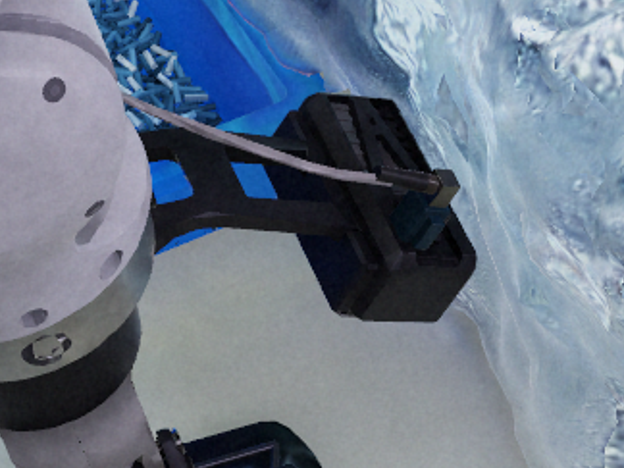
Prompt: Any idea how far the point at (314,10) is from the point at (218,76) (centimetres)? No need to be exact. Use a full sentence.
Response: The point at (314,10) and the point at (218,76) are 8 centimeters apart.

Prompt: depth from camera for the point at (218,76)
In centimetres, please. No need to be exact. Use a full sentence.
Response: From the viewpoint of this photo, the point at (218,76) is 88 centimeters away.

Prompt: depth check: the point at (615,336) vs the point at (62,35), which is farther
Use a full sentence.
Response: Looking at the point at (615,336) and the point at (62,35), the one further back is the point at (615,336).

